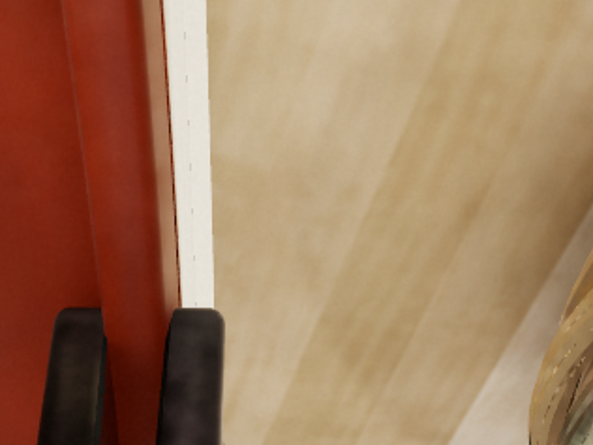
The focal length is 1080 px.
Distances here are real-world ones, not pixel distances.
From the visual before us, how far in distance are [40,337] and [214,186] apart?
4.63 inches

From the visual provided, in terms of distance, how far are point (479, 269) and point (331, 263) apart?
37 millimetres

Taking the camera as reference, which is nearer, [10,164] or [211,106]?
[10,164]

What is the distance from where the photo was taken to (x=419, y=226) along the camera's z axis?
0.265m

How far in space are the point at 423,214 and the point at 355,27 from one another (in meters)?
0.055

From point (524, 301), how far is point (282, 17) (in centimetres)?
10.4

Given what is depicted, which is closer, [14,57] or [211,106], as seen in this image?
[14,57]

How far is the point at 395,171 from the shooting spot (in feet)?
0.832

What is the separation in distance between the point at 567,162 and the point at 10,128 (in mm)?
167

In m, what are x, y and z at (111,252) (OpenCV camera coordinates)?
(-0.020, 0.003, 0.116)

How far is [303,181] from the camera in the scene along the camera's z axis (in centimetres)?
25.4

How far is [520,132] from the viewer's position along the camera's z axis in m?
0.248

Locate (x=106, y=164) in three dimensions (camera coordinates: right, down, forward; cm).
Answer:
(-1.9, -0.6, 10.8)

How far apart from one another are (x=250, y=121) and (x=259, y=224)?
3.0 centimetres

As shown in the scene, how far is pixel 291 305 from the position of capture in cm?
27.9

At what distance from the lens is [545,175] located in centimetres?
25.7

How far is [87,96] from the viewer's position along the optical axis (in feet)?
0.337

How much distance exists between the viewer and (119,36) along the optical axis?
0.098 metres

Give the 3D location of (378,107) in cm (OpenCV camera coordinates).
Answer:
(1.8, -2.6, 24.2)

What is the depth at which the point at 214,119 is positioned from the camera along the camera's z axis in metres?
0.241
